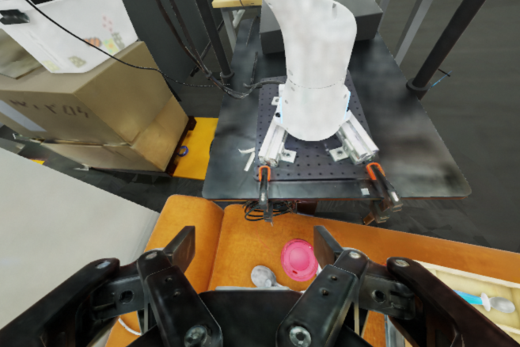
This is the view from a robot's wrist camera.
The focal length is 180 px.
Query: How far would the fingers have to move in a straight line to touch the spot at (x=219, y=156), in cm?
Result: 40.9 cm away.
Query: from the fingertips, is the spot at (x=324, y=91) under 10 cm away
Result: No
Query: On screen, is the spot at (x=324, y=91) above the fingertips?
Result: Yes.
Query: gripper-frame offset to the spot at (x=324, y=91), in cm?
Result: The gripper should go 12.3 cm right, 17.1 cm up and 18.3 cm forward.
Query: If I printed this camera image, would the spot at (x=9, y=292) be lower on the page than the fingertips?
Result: Yes.
